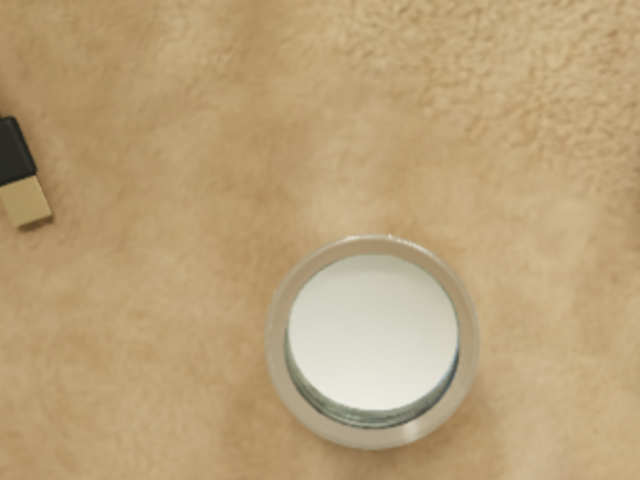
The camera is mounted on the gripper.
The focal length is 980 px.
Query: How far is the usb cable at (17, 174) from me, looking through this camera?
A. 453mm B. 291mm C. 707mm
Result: B
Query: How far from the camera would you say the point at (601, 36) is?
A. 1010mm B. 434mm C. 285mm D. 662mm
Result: C
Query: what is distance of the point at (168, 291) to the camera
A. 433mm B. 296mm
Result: B
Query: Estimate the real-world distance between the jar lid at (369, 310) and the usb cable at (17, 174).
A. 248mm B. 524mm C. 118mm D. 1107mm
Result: C
